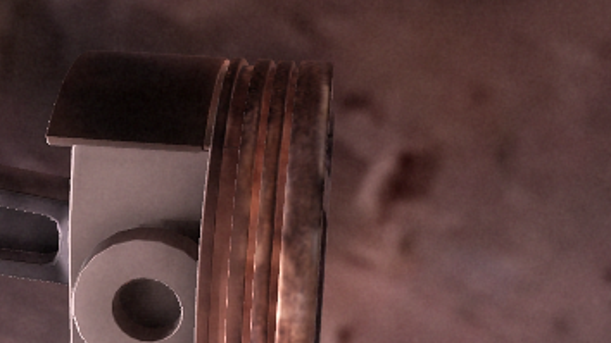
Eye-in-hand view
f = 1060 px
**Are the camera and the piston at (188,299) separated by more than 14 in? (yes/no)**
No.

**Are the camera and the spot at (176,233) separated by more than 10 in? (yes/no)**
No.

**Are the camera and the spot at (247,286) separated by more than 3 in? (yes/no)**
Yes.

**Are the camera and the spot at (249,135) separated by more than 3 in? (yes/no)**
Yes.

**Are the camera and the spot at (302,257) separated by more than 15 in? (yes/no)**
No.

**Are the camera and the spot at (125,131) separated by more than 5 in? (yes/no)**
Yes.

